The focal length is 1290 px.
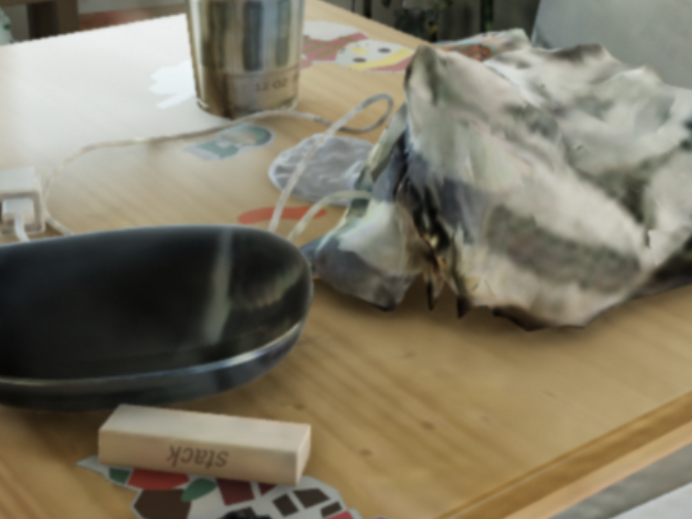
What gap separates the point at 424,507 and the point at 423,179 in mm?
163

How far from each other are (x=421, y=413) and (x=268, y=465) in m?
0.079

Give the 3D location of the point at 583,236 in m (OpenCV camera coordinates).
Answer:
(0.107, -0.010, 0.580)

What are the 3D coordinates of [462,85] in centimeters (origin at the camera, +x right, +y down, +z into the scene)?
(5.2, -7.7, 57.1)

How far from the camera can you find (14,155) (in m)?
0.764

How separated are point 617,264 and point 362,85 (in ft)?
1.084

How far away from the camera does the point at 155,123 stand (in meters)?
0.814

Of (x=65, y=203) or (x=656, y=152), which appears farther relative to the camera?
(x=65, y=203)

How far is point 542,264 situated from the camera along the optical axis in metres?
0.562

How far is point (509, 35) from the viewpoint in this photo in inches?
80.05

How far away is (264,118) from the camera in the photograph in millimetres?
824

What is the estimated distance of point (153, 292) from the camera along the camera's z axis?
1.638 ft

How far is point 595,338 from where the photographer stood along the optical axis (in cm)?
58.1

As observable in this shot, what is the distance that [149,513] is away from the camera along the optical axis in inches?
18.20

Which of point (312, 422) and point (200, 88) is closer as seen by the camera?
point (312, 422)

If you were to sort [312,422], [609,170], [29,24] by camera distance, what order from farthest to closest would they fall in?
[29,24] > [609,170] > [312,422]
